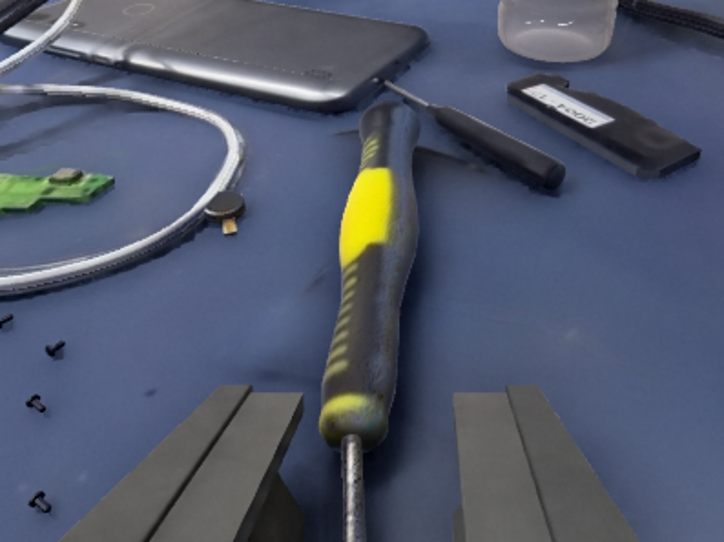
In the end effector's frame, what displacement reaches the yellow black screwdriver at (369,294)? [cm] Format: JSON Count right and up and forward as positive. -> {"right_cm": -0.4, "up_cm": 1.8, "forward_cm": 2.7}
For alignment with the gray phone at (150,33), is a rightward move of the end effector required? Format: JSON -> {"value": false}
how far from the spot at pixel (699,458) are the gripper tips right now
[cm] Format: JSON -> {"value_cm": 5.4}
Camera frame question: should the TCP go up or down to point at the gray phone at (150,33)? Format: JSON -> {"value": "up"}
